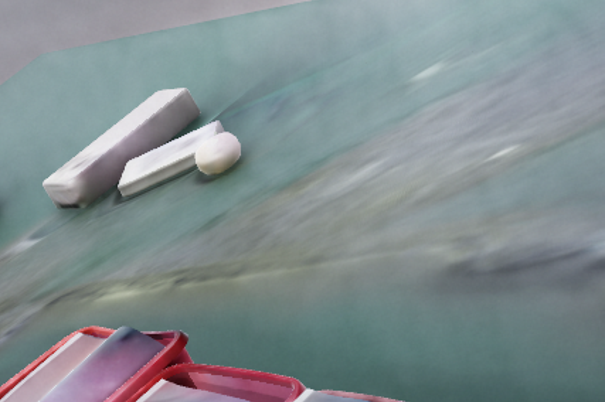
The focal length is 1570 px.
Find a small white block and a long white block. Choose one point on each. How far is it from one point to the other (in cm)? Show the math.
Small white block: pixel (153, 169), depth ≈ 153.0 cm
Long white block: pixel (155, 122), depth ≈ 161.9 cm
Difference across the image ≈ 4.8 cm
Depth difference = 161.9 - 153.0 = 8.9 cm
Straight-line distance = √(difference across the image² + depth difference²) = √(4.8² + 8.9²) = 10.1 cm
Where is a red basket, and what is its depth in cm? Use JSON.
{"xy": [174, 337], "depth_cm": 101.7}
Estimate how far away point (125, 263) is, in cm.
138.5
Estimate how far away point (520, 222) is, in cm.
106.9
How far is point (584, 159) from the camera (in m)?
1.10
